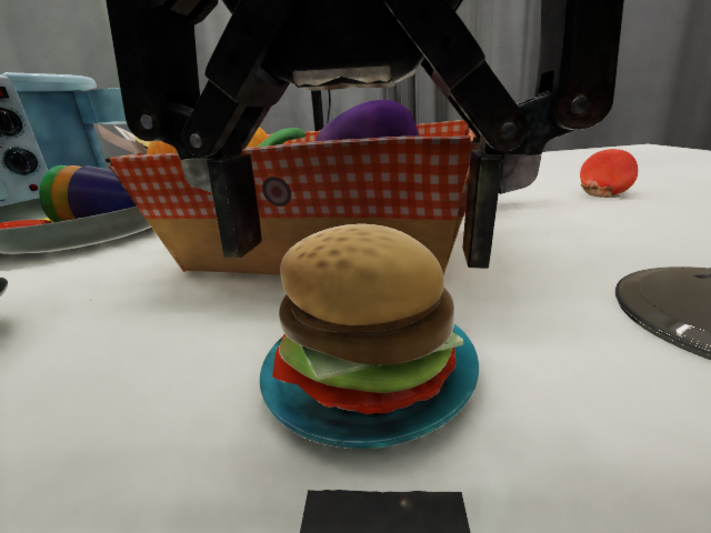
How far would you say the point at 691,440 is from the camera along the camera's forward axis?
125 mm

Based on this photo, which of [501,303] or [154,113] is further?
[501,303]

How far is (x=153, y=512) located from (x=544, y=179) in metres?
0.600

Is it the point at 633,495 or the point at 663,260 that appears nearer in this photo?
the point at 633,495

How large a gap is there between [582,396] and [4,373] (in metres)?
0.286

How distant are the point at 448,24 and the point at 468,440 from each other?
0.438ft

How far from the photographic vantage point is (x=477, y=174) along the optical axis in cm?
11.2

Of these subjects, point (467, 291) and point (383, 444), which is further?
point (467, 291)

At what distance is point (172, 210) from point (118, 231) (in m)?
0.187

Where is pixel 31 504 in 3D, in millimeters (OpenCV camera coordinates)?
(-110, 81, 123)

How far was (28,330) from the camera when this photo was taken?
238mm

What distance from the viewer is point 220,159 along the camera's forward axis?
0.414 feet

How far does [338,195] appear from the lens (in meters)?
0.226

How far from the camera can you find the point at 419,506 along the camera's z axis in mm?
112

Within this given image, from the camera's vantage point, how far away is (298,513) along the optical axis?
11.3 cm

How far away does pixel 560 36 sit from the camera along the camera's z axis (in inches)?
3.78

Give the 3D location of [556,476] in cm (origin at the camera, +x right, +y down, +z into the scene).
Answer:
(6.5, 6.8, 11.7)
